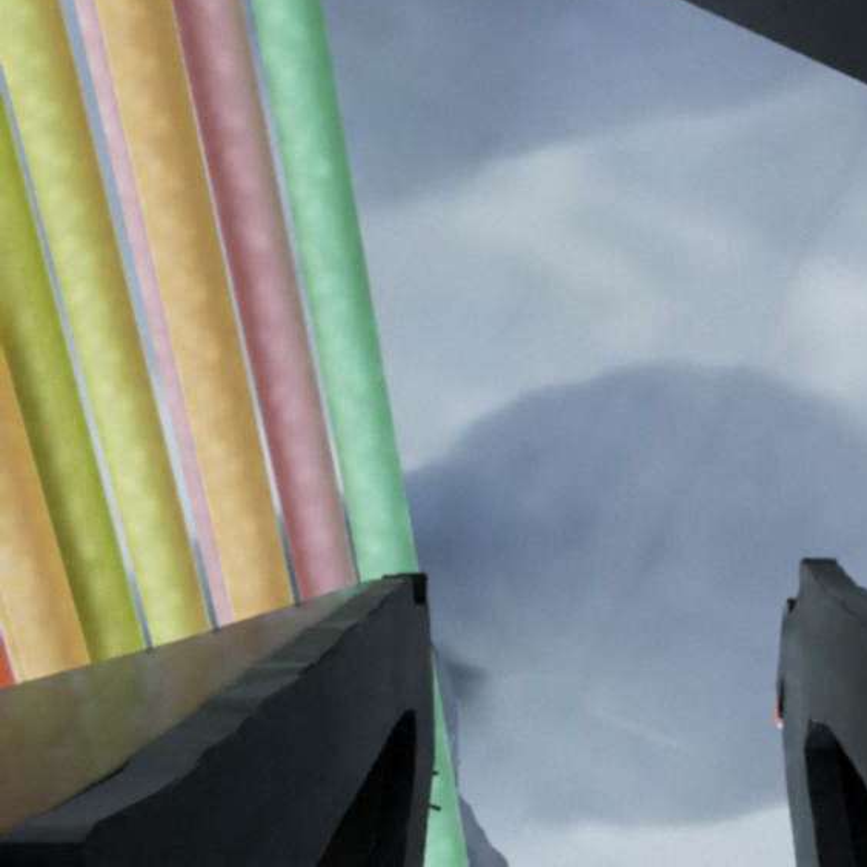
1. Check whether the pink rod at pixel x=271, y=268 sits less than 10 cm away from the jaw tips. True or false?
True
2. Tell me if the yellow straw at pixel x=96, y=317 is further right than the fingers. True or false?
False
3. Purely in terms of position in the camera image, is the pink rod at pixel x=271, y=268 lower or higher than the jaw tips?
Higher
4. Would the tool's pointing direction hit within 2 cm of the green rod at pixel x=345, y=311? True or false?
False
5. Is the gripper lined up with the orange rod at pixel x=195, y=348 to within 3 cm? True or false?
False
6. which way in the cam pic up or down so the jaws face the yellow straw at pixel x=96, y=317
Up
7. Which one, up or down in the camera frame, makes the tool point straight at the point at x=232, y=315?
Up
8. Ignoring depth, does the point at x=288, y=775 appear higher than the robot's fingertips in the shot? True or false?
False
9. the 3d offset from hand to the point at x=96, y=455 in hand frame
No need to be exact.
Left: 5 cm, then up: 0 cm, then forward: 3 cm
